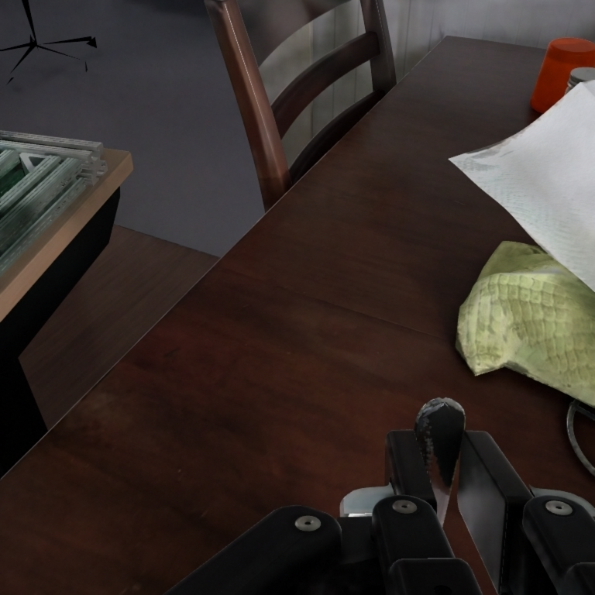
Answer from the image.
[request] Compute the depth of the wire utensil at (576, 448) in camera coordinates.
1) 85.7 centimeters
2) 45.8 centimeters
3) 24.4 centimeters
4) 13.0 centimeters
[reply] 2)
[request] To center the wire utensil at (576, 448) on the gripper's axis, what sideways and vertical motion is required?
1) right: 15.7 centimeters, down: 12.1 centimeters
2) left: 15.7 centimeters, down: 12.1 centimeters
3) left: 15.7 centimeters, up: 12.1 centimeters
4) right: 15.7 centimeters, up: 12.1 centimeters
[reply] 1)
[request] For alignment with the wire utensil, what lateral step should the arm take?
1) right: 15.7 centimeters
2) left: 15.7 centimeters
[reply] 1)
